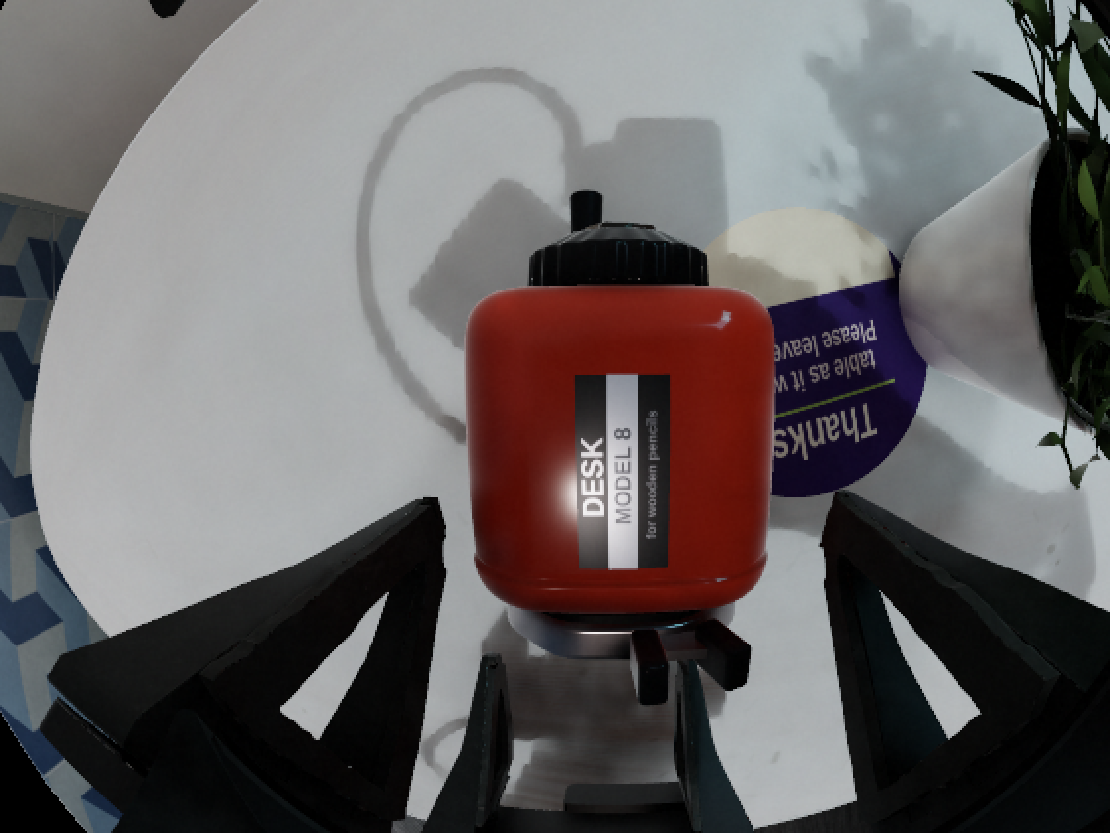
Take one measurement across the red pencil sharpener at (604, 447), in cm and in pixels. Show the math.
Actual size ~ 5.7 cm
Edge pixels: (466, 447), (773, 447)
Size in pixels = 773 - 466 = 307 px
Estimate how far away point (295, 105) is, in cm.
18.9
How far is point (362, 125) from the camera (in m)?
0.19
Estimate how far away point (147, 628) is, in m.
0.03
